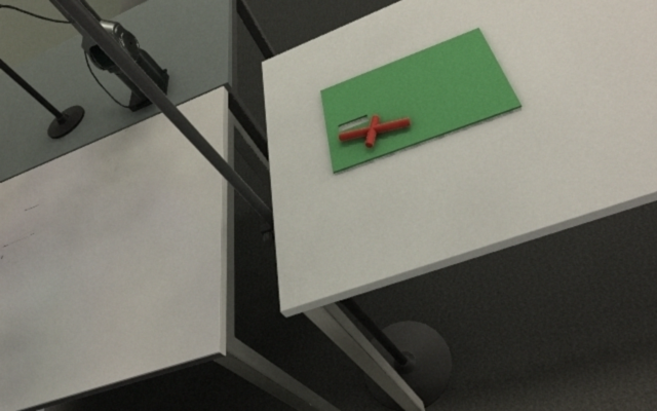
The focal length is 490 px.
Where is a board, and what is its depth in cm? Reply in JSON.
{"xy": [473, 89], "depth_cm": 77.4}
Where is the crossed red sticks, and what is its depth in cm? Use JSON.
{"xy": [347, 136], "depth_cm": 80.8}
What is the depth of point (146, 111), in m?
1.147
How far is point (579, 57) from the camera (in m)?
0.737
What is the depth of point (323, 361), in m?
1.402
